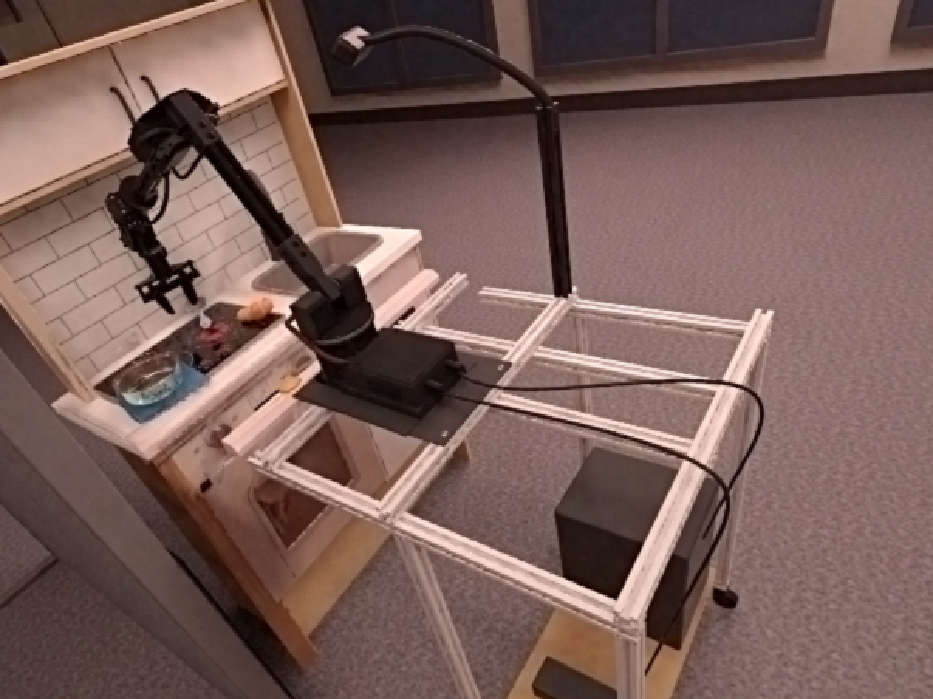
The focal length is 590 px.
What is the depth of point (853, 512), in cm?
119.4
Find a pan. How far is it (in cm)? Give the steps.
Position in the image: (140, 385)
Edges: (125, 398), (177, 356)
Apparent size = √((177 − 125)² + (398 − 356)²) = 67 px
Real size ≈ 9.6 cm
Depth = focal length × real size / apparent size = 590 × 9.6 / 67 = 84.5 cm
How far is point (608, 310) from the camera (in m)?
0.832
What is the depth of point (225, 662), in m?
0.800
